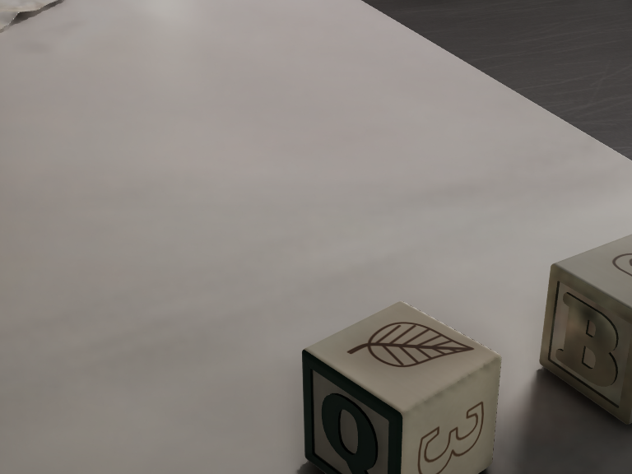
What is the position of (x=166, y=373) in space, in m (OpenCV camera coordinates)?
(-0.038, 0.035, 0.248)

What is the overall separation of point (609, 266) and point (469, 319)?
0.159 ft

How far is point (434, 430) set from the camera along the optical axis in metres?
0.19

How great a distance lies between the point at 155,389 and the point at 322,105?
0.678 feet

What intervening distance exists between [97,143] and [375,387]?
0.23 meters

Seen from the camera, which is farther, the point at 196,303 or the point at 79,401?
the point at 196,303

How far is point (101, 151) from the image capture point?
378 mm

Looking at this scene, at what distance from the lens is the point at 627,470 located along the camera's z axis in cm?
21.3

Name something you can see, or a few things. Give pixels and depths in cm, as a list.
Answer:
- letter cube [626,318]: 21.6 cm

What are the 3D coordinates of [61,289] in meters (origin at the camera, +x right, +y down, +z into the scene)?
(-0.075, 0.015, 0.286)

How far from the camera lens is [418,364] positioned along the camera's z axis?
0.20 metres

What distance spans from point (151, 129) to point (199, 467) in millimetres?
210

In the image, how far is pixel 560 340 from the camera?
23.8cm

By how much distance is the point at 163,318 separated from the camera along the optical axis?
0.27 m

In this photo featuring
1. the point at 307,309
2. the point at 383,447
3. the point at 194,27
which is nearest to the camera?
the point at 383,447

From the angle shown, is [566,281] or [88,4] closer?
[566,281]

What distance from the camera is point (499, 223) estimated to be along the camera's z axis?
319 mm

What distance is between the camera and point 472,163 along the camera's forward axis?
0.36 m
